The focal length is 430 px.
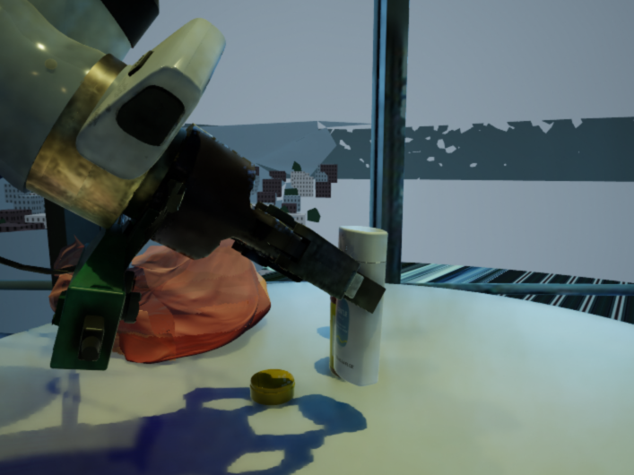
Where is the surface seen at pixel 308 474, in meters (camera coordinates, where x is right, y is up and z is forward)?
(-0.006, -0.158, 0.287)

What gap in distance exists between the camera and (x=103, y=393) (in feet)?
1.281

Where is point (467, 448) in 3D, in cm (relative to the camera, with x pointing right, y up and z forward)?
(11.1, -15.5, 31.7)

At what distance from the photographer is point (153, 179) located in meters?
0.236

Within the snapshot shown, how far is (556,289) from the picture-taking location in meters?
1.296

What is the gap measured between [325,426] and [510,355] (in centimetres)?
25.4

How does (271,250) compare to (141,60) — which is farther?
(271,250)

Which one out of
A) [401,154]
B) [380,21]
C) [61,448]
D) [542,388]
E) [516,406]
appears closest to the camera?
[61,448]

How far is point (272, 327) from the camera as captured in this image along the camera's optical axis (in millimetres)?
567

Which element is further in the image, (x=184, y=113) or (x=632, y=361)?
(x=632, y=361)

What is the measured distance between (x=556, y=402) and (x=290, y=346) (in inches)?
10.74

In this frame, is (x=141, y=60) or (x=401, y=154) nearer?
(x=141, y=60)

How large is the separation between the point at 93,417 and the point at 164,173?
0.238 metres

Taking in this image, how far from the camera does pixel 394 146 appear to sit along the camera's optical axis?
1216 mm

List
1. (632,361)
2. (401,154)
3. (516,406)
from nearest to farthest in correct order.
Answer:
(516,406), (632,361), (401,154)

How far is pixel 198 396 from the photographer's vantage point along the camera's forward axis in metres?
0.387

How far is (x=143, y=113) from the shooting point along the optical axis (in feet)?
0.658

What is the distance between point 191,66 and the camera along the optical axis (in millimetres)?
193

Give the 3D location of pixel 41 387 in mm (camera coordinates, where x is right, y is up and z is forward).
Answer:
(-257, -140, 401)

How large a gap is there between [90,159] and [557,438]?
1.217ft

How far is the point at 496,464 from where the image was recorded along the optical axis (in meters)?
0.299

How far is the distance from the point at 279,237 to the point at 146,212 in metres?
0.074

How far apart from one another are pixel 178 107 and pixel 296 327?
414 mm
